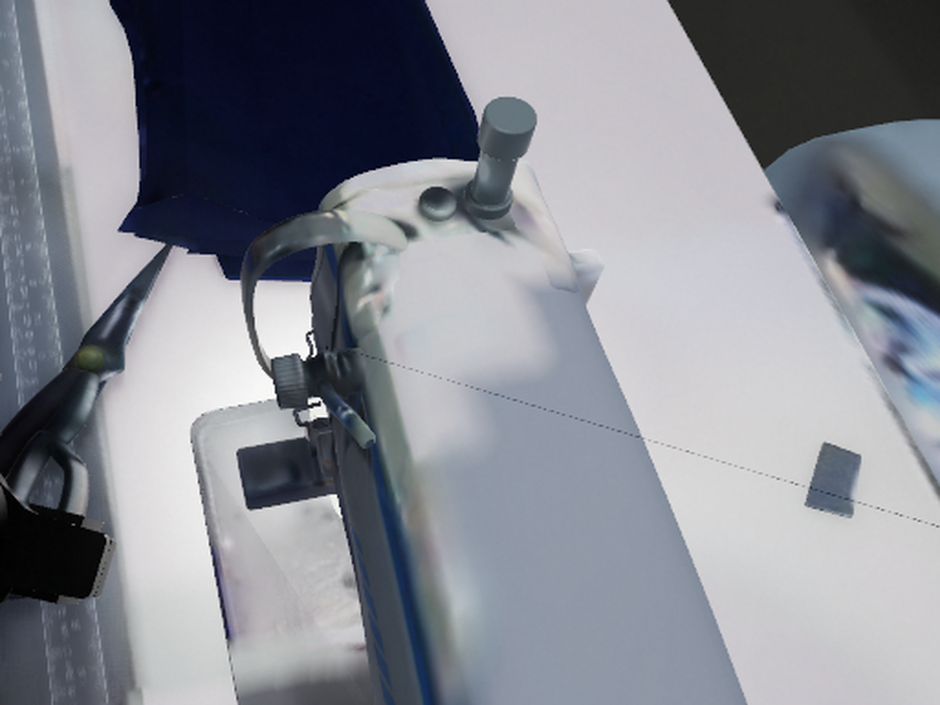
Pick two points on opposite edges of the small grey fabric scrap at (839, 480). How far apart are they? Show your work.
Actual size: about 2.7 cm
Edges: (813, 473), (857, 486)
Apparent size = sqrt((857 - 813)^2 + (486 - 473)^2) = 46 px
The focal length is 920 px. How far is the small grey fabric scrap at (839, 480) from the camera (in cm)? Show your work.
Depth = focal length * actual size / apparent size = 920 * 2.7 / 46 = 54.0 cm
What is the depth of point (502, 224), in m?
0.310
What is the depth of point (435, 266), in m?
0.296
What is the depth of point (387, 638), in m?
0.284
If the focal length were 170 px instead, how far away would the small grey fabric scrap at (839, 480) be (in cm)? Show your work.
Depth = focal length * actual size / apparent size = 170 * 2.7 / 46 = 10.0 cm
